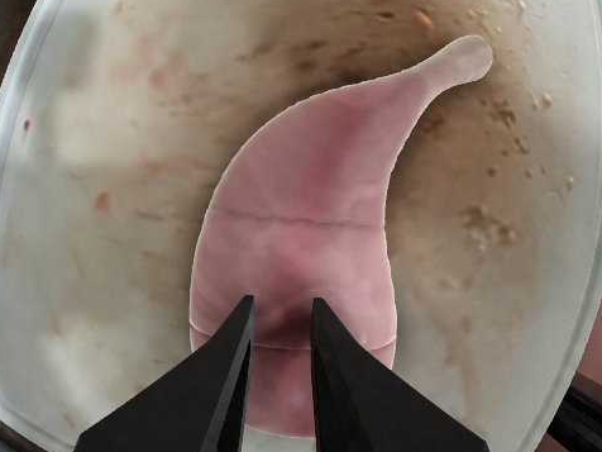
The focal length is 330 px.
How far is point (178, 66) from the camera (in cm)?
14.5
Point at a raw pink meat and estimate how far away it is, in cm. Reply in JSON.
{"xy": [339, 163], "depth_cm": 11.3}
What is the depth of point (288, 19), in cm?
14.6
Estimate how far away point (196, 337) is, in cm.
11.7
